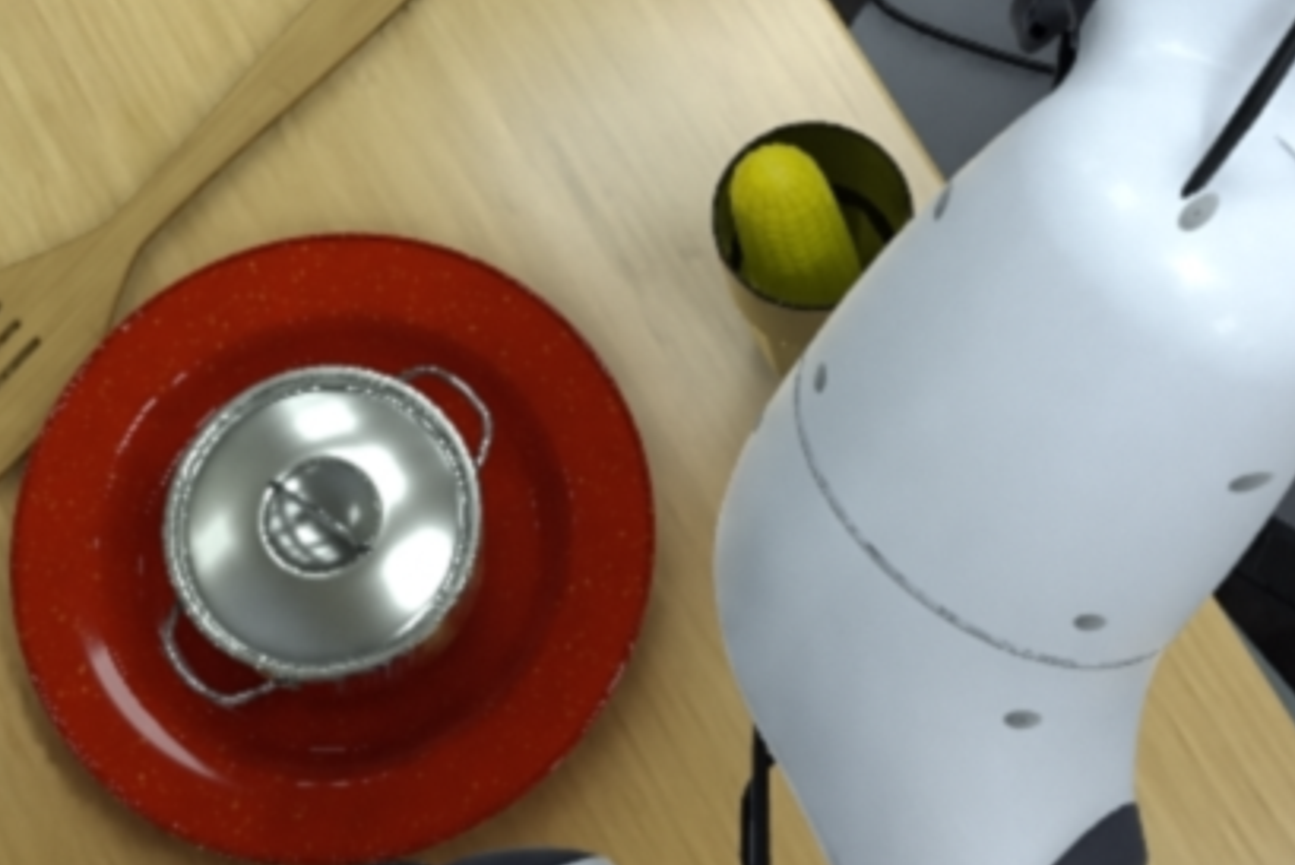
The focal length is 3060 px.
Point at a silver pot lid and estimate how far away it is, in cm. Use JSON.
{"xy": [311, 483], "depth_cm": 117.6}
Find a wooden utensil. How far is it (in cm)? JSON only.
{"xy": [49, 296], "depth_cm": 127.2}
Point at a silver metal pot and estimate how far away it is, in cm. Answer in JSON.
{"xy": [378, 682], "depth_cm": 118.1}
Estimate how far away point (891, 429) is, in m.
0.682
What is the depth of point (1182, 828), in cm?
116.5
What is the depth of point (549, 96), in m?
1.304
